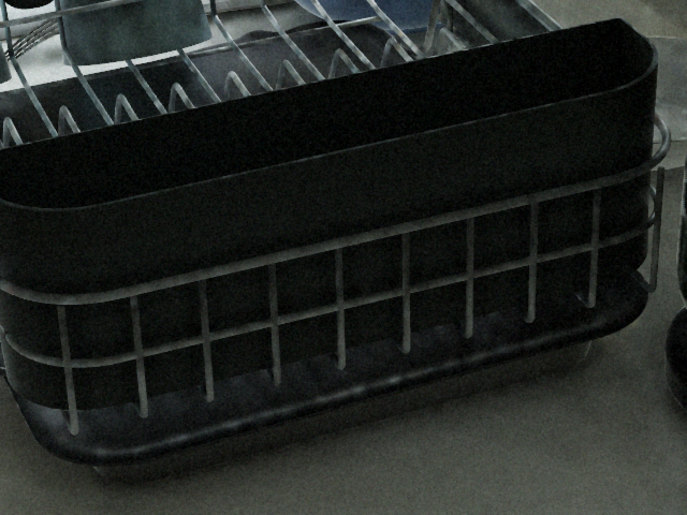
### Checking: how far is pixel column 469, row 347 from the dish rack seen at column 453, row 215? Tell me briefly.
Roughly 105 mm.

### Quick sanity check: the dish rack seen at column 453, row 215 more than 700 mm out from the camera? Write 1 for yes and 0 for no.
1

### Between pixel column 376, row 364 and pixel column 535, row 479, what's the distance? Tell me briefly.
Just about 96 mm.

